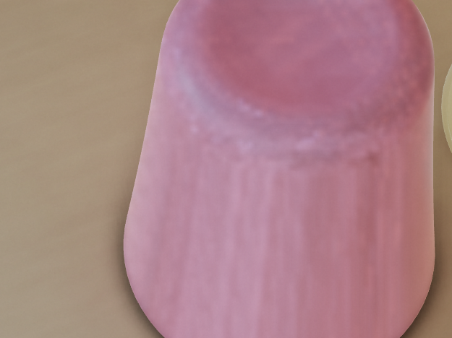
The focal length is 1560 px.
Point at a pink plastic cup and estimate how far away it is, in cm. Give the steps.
Position in the image: (257, 280)
Edge pixels: (132, 192), (433, 192)
Size in pixels = 433 − 132 = 301 px
Physical size ≈ 6.6 cm
Distance from the camera = focal length × physical size ÷ size in pixels = 1560 × 6.6 ÷ 301 = 34.2 cm
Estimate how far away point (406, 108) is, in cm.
30.0
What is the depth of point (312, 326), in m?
0.340
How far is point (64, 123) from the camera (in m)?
0.400
